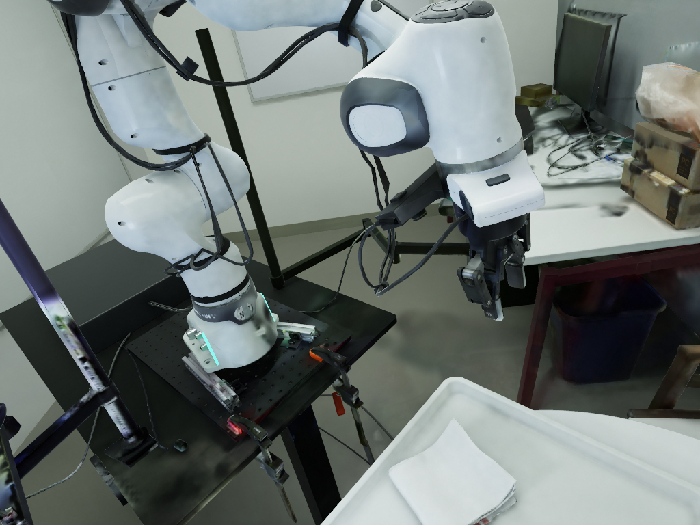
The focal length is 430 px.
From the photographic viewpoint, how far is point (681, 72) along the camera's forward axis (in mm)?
1236

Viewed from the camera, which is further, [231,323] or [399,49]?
[231,323]

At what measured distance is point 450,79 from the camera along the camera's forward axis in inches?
14.74

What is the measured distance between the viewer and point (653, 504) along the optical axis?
0.660 meters

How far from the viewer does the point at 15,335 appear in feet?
3.899

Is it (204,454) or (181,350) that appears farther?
(181,350)

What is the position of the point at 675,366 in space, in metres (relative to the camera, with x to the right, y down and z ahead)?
(0.810, 0.257, 1.080)

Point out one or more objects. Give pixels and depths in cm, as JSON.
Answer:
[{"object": "folded white towel", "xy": [435, 480], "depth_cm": 72.8}]

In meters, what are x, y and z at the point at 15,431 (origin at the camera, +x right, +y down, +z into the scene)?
(-0.504, 0.254, 0.654)

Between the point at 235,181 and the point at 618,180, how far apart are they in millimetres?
1491

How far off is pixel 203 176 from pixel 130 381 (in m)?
0.520

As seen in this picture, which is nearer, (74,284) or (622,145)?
(74,284)

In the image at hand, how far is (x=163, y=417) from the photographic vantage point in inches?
32.81

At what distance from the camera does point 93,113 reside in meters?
0.641

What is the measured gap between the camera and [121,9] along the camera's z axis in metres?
0.534

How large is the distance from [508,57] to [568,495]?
668mm

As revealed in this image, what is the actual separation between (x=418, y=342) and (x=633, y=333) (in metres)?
0.893

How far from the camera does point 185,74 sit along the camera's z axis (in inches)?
20.35
